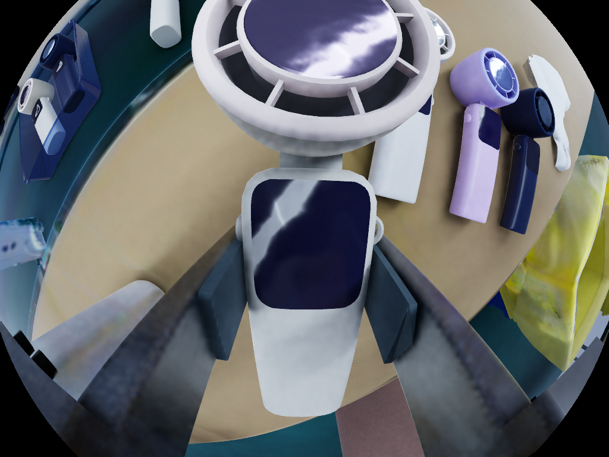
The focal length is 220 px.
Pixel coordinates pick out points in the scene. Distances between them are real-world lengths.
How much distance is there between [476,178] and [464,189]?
0.047ft

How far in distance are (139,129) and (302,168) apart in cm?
19.9

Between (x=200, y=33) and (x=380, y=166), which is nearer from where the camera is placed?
(x=200, y=33)

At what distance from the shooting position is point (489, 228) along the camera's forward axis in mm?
176

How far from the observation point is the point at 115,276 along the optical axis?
172 millimetres

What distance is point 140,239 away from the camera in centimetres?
16.8

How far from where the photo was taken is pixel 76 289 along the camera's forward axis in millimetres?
173

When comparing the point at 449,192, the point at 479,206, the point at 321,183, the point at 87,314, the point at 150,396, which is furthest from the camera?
the point at 449,192

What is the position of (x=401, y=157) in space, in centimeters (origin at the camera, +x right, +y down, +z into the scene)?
(6.6, -4.8, 13.6)

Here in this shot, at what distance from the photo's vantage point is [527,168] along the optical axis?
135 millimetres

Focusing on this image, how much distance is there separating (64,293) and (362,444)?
49.5 centimetres

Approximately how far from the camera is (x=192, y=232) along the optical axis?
168 millimetres

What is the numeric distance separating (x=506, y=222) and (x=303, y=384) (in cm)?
23.5

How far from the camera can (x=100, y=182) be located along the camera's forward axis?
158mm

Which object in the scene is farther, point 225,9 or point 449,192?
point 449,192

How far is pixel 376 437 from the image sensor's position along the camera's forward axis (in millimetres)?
211

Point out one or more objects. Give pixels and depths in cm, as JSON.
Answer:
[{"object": "white handheld fan", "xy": [302, 326], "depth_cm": 6.1}, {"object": "light purple handheld fan", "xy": [472, 196], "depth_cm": 14.3}, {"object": "dark blue handheld fan", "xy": [522, 124], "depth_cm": 13.0}]

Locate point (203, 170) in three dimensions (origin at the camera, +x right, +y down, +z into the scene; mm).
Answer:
(-82, -47, 162)
